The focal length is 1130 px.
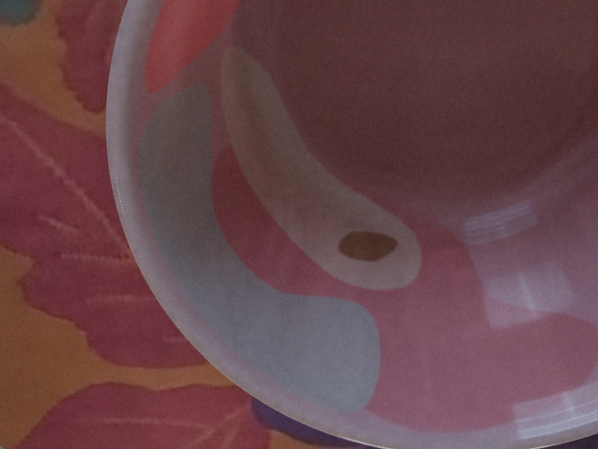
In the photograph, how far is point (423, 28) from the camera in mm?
266

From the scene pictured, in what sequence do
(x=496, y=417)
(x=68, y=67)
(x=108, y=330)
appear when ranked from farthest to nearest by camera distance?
(x=108, y=330), (x=68, y=67), (x=496, y=417)

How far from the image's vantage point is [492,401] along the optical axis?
0.25 meters

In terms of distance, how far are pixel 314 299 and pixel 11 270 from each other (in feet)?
0.29

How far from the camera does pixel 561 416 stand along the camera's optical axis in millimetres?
242

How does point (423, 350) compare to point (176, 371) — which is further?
point (176, 371)

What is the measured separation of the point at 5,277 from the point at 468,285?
12.0 centimetres

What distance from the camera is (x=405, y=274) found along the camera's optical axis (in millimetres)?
274

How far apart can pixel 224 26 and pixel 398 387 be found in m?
0.09

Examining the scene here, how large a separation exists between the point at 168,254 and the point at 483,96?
9.6 centimetres

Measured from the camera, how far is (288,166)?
27.5 centimetres

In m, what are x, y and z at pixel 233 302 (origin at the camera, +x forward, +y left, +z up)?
(0.236, 0.014, -0.016)

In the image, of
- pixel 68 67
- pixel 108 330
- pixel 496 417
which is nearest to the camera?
pixel 496 417

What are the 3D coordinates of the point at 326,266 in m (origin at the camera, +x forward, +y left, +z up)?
(0.266, -0.007, -0.010)

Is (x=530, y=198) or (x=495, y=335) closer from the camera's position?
(x=495, y=335)

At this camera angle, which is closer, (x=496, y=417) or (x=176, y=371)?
(x=496, y=417)

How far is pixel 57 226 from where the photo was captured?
28.9 centimetres

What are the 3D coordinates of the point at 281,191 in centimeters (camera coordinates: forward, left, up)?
(27.0, 0.4, 0.8)

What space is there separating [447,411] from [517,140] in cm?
7.4

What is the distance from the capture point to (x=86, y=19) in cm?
26.4

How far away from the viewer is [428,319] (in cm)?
26.5

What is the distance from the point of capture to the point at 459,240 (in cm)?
28.3

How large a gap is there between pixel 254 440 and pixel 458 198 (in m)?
0.09
